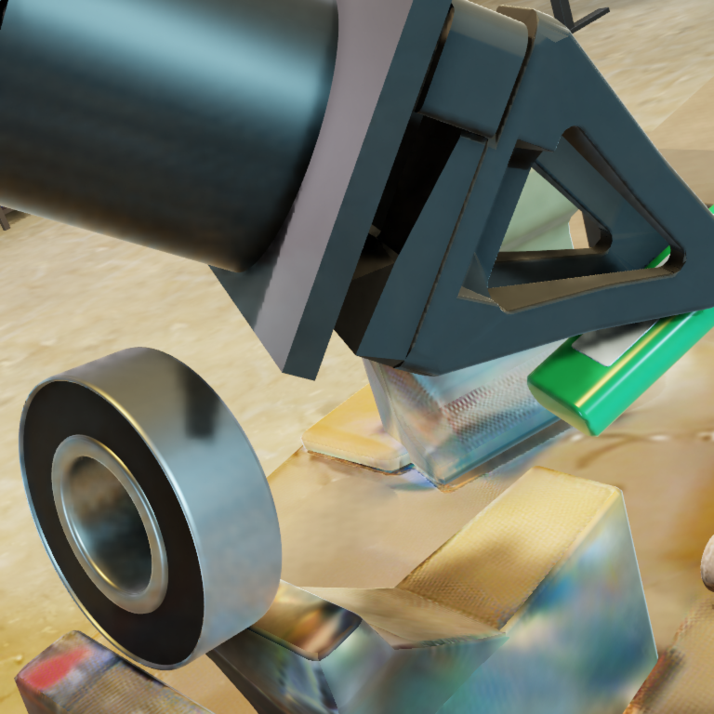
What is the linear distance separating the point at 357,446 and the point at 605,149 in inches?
11.51

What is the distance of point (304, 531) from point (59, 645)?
0.694 feet

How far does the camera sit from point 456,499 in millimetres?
460

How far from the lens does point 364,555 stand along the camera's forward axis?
1.459 feet

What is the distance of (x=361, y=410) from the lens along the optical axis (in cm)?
51.8

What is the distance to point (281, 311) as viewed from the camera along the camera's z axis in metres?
0.19

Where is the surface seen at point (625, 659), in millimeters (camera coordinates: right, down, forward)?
(81, 92, 349)

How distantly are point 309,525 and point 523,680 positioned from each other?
0.576ft

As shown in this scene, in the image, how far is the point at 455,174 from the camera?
0.654 ft

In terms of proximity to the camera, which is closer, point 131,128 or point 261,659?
point 131,128

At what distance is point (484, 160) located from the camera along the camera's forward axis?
19.9 cm

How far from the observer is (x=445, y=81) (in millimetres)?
190

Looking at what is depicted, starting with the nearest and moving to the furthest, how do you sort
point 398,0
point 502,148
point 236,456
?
1. point 398,0
2. point 502,148
3. point 236,456

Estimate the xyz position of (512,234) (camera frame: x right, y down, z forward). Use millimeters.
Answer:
(61, -48, 453)

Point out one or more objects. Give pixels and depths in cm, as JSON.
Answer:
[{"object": "ball bearing", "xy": [170, 566], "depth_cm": 22.2}]

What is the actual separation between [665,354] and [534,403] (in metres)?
0.23

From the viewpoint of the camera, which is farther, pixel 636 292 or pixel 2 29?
pixel 636 292

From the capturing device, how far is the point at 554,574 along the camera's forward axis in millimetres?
313
